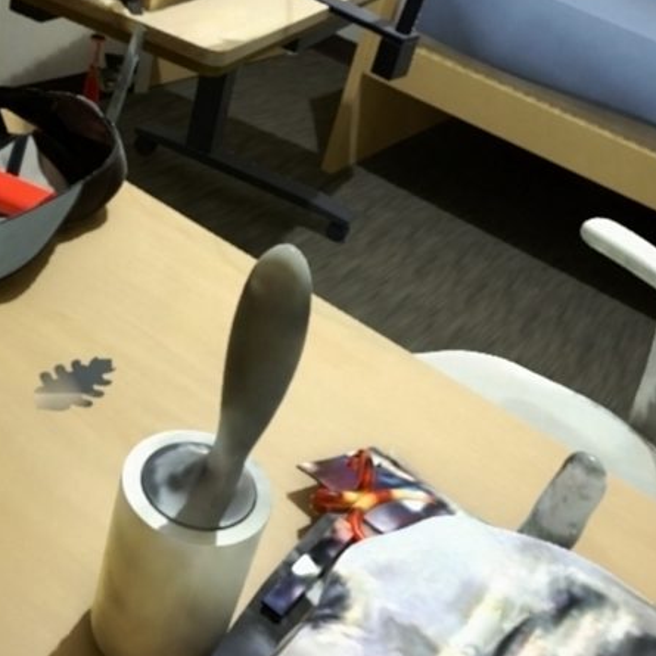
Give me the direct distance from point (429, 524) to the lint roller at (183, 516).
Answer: Roughly 16.4 cm.
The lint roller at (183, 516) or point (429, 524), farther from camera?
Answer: My answer is point (429, 524).
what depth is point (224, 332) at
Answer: About 63.4 cm.
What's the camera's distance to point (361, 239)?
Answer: Depth: 242.1 cm.
